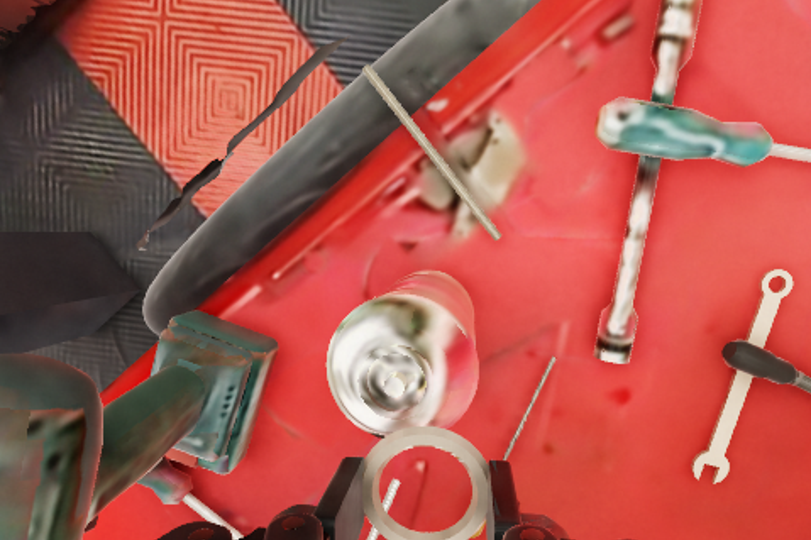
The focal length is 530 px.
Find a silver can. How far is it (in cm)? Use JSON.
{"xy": [405, 327], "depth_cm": 21.0}
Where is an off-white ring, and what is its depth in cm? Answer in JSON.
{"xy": [413, 434], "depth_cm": 15.5}
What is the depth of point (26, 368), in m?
0.191
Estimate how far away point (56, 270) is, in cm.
81.0
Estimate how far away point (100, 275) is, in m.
0.891
